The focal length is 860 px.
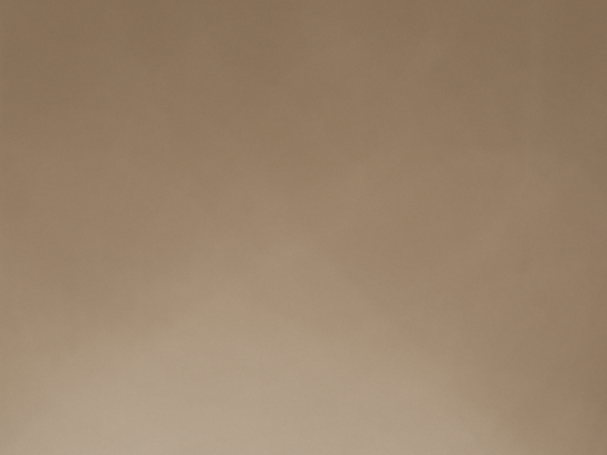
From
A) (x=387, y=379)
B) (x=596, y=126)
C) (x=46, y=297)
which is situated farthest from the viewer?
(x=387, y=379)

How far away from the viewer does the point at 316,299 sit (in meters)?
0.105

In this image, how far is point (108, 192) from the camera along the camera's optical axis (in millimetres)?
86

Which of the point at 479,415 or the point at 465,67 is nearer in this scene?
the point at 465,67

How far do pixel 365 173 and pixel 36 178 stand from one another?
0.032 metres

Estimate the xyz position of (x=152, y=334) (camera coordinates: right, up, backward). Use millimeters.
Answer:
(-19, -13, -108)

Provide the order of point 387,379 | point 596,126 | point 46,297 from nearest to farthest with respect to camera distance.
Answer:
point 596,126
point 46,297
point 387,379

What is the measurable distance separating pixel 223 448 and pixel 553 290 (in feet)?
0.236

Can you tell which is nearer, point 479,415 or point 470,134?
point 470,134

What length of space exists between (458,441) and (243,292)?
34mm

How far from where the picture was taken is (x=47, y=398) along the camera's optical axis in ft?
0.345

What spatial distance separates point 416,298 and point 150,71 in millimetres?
40

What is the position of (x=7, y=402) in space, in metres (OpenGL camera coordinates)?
(-0.034, -0.020, -0.098)

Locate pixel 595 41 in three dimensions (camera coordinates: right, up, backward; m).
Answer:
(0.022, 0.014, -0.065)

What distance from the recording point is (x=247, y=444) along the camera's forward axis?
0.136 meters

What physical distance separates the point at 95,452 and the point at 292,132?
0.064 meters

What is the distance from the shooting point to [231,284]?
0.103 metres

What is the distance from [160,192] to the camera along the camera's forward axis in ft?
0.291

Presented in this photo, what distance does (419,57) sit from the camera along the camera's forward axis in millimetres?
76

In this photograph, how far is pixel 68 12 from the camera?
0.227 ft

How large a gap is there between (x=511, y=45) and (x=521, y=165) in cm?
1.1

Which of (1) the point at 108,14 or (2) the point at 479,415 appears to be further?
(2) the point at 479,415

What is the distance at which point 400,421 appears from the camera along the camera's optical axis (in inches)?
4.65
